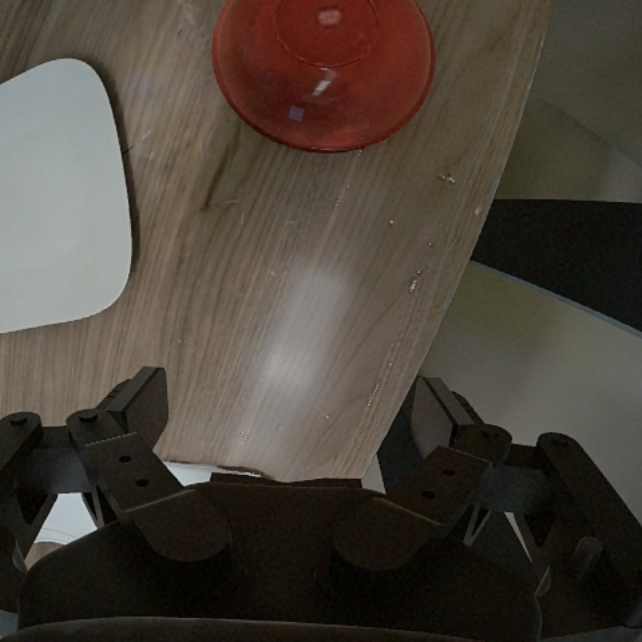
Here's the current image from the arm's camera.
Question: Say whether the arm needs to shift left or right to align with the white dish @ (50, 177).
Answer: I'm going with left.

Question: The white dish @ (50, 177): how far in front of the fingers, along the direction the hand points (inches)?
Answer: Approx. 7.2 inches.

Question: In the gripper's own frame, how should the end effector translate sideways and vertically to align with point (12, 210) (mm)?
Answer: The gripper should go 242 millimetres to the left and 71 millimetres up.

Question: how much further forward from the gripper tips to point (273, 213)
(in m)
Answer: Still 0.184 metres.

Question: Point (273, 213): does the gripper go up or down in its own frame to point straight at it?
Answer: For pointing at point (273, 213), the required vertical shift in gripper coordinates is up.

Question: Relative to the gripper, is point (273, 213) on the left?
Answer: Yes

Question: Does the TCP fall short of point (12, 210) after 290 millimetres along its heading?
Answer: No

